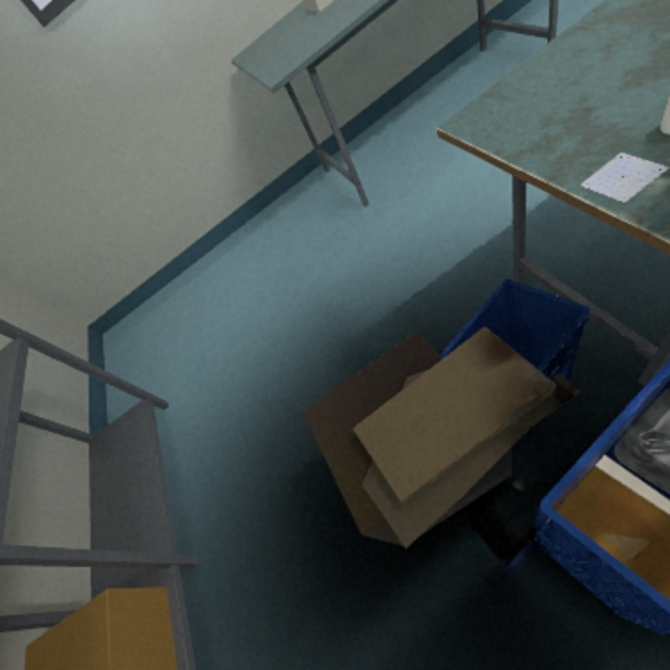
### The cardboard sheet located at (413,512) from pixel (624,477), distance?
about 50.8 cm

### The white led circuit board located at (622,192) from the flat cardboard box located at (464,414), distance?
about 53.6 cm

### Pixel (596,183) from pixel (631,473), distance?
about 65.6 cm

